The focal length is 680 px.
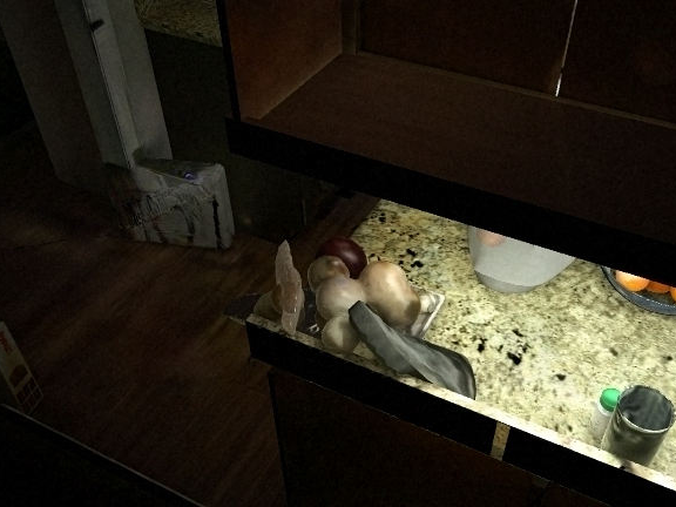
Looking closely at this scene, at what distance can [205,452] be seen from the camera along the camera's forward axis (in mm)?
2202

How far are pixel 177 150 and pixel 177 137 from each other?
7.0 centimetres

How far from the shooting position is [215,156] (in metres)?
2.809

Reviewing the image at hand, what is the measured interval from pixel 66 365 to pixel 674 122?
2201 mm

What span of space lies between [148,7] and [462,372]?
195.1cm

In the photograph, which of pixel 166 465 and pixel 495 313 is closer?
pixel 495 313

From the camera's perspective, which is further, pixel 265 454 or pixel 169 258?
pixel 169 258

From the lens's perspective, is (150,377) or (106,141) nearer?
(150,377)

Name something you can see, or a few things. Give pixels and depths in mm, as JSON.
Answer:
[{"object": "metal canister", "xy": [630, 434], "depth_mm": 1013}, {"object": "tall white carton", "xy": [12, 370], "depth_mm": 2208}]

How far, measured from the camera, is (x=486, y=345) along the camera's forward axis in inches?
51.71

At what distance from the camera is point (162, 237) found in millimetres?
2946

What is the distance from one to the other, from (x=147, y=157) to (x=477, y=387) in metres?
1.963

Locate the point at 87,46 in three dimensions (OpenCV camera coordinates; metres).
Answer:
(-0.867, -0.719, 2.407)

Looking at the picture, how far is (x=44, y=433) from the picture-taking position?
223.7 centimetres

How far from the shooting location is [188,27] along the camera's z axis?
2.464 metres

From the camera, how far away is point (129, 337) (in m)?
2.582

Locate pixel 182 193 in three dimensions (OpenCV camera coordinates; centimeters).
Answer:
(-61.9, -24.1, 274.6)

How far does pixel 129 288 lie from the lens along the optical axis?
278.1 cm
